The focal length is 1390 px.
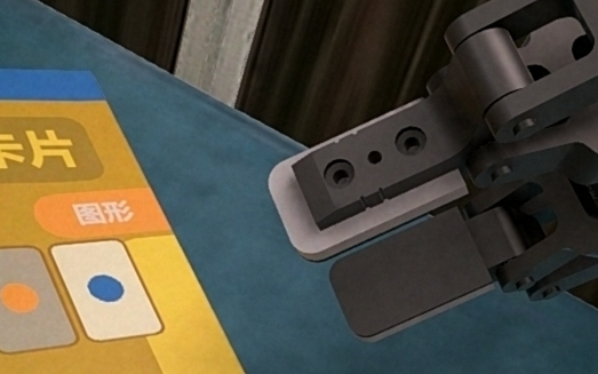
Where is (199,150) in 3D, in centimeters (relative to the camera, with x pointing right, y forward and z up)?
(-4.2, 58.1, 1.5)

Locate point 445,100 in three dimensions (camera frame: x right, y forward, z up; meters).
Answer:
(0.030, 0.280, 0.018)

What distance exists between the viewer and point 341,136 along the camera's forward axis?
0.293 metres

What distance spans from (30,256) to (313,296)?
0.769 ft

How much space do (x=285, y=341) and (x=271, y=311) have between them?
14 millimetres

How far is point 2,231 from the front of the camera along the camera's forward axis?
32.4 centimetres

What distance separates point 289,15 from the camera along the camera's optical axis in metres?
0.975

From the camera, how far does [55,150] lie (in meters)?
0.349

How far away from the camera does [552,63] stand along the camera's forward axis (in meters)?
0.291

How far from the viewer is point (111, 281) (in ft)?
1.068

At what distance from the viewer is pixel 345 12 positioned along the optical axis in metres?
0.955

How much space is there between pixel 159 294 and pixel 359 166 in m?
0.071

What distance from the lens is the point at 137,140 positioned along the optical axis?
577 mm

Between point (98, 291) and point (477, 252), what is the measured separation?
0.096 m

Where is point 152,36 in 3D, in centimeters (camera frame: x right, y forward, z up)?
(-11.1, 105.0, 11.4)

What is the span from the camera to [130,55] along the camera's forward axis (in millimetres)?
608
